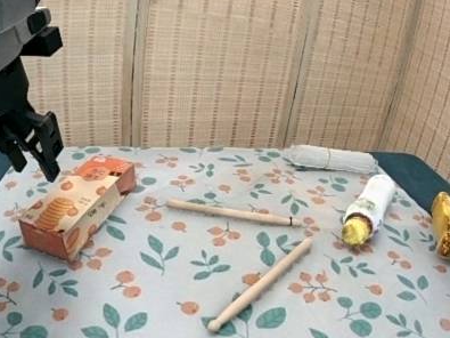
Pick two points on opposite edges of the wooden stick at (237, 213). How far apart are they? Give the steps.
Actual size ~ 23.9 cm
Opposite edges: (166, 203), (301, 223)
Size in the image = sqrt((301 - 166)**2 + (223 - 203)**2) = 136 px
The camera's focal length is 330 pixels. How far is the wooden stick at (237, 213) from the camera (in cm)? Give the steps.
Depth = focal length * actual size / size in the image = 330 * 23.9 / 136 = 58.0 cm
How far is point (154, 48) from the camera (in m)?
0.774
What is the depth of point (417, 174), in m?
0.877
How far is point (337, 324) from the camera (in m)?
0.390
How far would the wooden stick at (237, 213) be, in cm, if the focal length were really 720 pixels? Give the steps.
Depth = focal length * actual size / size in the image = 720 * 23.9 / 136 = 126.5 cm
